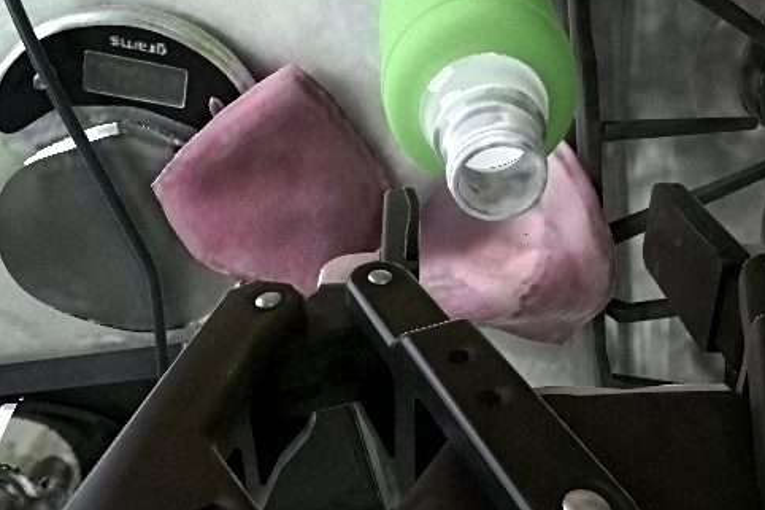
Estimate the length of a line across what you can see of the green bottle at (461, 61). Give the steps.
Real size ≈ 6.3 cm
Edge pixels: (381, 61), (575, 61)
Apparent size = 575 - 381 = 194 px
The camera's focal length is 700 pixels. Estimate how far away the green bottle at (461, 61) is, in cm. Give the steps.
Depth = focal length · real size / apparent size = 700 · 6.3 / 194 = 22.7 cm
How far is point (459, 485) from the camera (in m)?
0.083
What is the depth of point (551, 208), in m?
0.377
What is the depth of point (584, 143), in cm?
37.0
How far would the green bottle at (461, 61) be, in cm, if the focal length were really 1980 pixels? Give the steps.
Depth = focal length · real size / apparent size = 1980 · 6.3 / 194 = 64.3 cm
